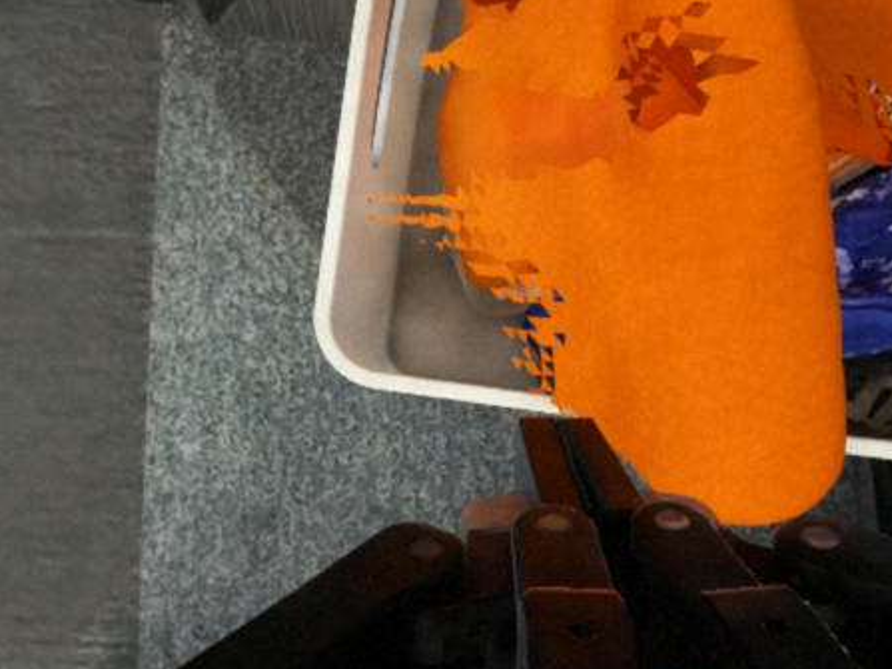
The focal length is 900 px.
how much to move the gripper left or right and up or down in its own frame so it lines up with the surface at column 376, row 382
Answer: left by 3.5 centimeters / down by 4.7 centimeters
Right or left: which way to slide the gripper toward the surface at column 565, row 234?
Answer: right
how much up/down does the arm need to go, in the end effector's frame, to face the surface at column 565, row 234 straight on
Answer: up by 1.8 centimeters
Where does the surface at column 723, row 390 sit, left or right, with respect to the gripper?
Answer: right
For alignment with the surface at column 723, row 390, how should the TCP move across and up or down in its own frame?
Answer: right by 7.1 centimeters / down by 2.4 centimeters
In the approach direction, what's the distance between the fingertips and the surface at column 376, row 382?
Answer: 16.8 centimeters
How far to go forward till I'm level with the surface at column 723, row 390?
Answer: 10.0 centimeters
